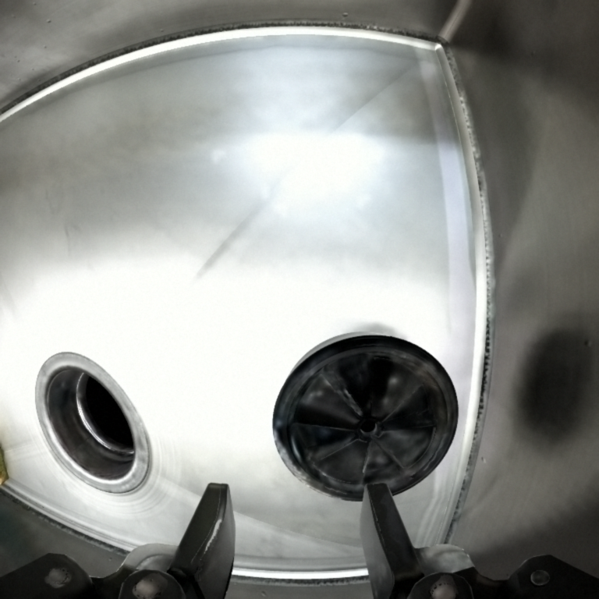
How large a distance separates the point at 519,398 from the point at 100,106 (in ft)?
1.027

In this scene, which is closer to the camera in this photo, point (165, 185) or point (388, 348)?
point (388, 348)

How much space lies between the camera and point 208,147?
0.147 metres

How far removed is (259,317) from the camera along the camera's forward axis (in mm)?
150

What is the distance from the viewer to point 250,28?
0.136 m

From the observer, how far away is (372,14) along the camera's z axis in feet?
0.399

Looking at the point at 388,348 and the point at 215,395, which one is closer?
the point at 388,348

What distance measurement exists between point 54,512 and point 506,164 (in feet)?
1.405

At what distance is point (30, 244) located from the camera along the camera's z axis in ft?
0.492

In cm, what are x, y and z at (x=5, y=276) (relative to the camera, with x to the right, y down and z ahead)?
(-23.7, -1.9, 15.1)

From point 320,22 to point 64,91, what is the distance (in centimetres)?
20.9

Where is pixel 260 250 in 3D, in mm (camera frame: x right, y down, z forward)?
(-20, -25, 149)

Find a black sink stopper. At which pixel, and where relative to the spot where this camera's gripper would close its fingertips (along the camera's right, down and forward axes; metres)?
(358, 372), offset (0.028, -0.028, 0.059)

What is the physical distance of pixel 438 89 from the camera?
0.142 m

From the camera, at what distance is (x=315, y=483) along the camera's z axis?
12.4 centimetres

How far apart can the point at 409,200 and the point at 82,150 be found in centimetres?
21.6

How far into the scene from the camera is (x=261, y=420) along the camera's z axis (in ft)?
0.498
